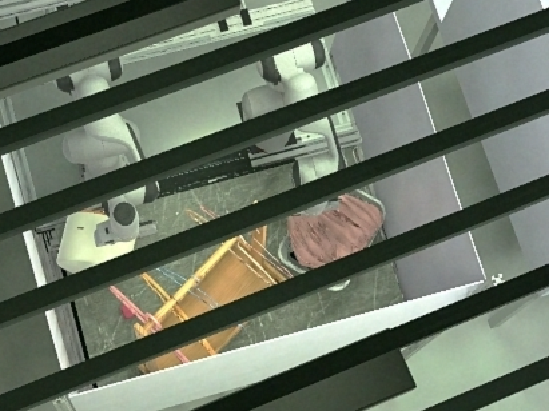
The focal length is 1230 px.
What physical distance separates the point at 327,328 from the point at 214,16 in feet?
4.575

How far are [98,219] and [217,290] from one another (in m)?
0.504

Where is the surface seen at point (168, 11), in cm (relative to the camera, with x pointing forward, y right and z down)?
(229.3, -19.7, -36.3)

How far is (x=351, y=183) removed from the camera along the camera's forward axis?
7.282ft

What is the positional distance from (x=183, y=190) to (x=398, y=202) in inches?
30.33

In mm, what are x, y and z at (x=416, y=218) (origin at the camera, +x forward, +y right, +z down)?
(4002, 460, 41)

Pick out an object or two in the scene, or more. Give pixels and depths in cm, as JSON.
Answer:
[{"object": "thick pink hanger", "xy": [130, 304], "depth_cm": 374.8}]

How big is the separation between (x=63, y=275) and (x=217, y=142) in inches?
86.11

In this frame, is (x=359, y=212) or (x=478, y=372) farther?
(x=478, y=372)

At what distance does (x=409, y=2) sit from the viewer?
7.739 ft

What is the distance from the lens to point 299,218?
4194 millimetres

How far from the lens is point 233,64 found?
227.6cm

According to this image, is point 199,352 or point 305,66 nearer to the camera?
point 305,66

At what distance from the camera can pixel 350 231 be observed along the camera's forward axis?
4241 mm

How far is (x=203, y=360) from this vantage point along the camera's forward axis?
3.371 m

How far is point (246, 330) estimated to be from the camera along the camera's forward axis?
4.232m

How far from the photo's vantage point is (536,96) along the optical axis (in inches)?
90.72

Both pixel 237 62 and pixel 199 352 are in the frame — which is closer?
pixel 237 62
